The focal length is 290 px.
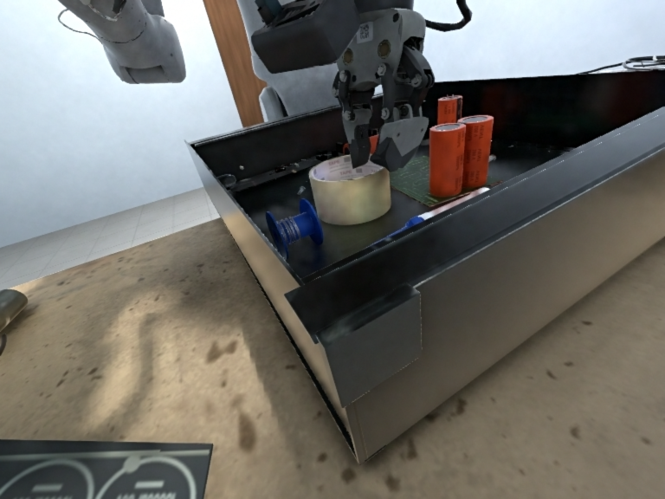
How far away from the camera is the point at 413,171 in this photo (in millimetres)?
414

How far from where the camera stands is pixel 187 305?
25.9 cm

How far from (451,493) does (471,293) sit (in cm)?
8.4

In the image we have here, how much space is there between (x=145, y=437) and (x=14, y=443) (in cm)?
5.5

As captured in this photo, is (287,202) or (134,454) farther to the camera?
(287,202)

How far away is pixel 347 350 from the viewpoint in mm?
86

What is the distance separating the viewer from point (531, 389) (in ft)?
0.49

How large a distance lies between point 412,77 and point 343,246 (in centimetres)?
15.4

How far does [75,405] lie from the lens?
19.1 cm

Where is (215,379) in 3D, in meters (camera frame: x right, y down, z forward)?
(-0.076, 0.083, 0.190)

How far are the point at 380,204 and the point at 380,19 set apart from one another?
0.16 meters

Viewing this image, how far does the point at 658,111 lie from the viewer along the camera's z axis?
0.20 m

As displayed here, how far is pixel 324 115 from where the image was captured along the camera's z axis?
0.52 meters

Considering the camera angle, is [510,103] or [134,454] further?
[510,103]

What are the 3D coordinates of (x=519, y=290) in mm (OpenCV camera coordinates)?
(86, 19, 136)

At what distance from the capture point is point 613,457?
123 millimetres

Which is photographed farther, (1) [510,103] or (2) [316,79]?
(2) [316,79]

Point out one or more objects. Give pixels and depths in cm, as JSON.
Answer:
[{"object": "tangled cables", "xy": [661, 60], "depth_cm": 42.5}, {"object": "blue spool", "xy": [281, 236], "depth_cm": 25.5}, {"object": "green circuit board", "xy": [448, 151], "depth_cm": 30.4}]
